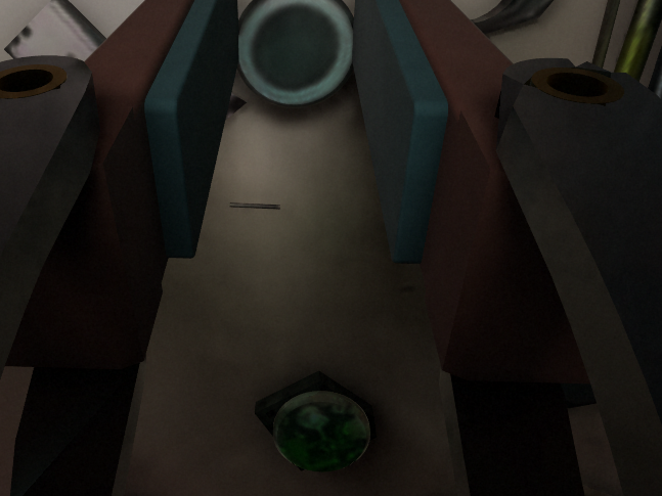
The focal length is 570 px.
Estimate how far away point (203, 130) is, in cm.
6.8
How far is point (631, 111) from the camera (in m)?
0.04
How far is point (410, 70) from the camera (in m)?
0.06
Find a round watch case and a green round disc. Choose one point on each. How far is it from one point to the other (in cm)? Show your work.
Round watch case: pixel (300, 30), depth ~ 10.7 cm
Green round disc: pixel (317, 434), depth ~ 15.5 cm
Difference across the image ~ 9.8 cm
Depth difference = 15.5 - 10.7 = 4.8 cm
Distance = sqrt(difference across the image**2 + depth difference**2) = sqrt(9.8**2 + 4.8**2) = 10.9 cm
